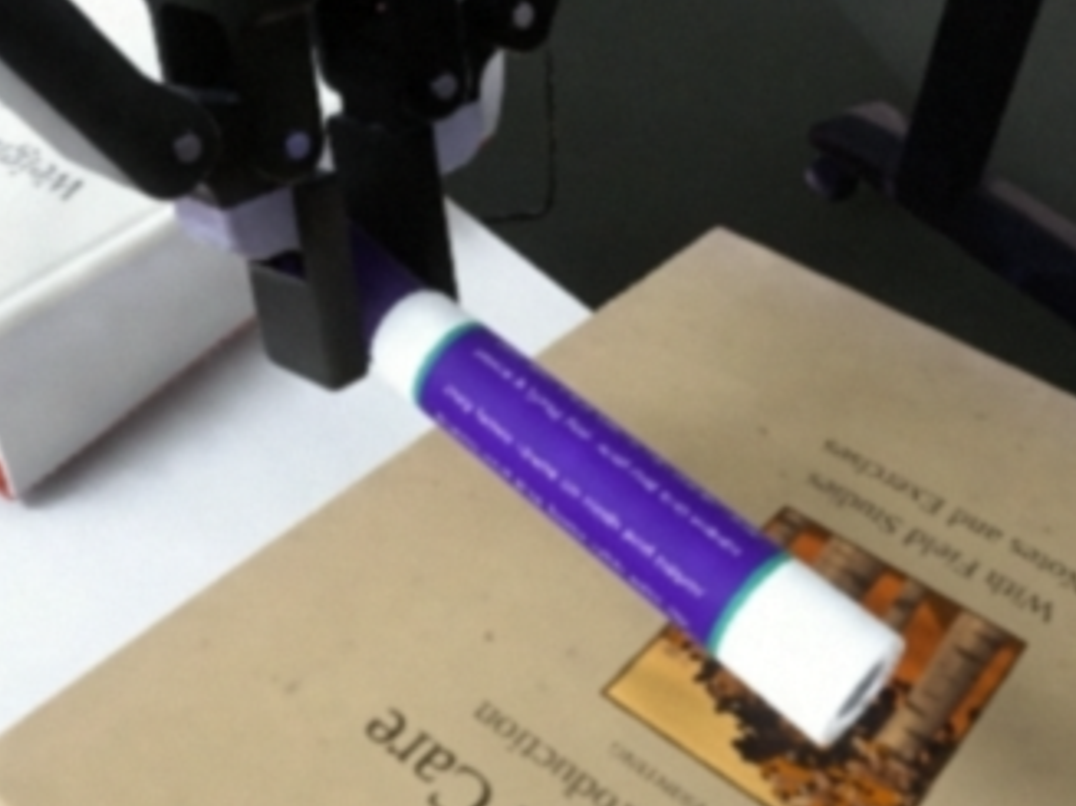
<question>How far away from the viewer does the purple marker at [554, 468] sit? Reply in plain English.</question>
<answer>The purple marker at [554, 468] sits about 20.6 centimeters away.</answer>
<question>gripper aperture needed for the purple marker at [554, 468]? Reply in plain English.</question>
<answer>Approximately 1.7 centimeters.</answer>
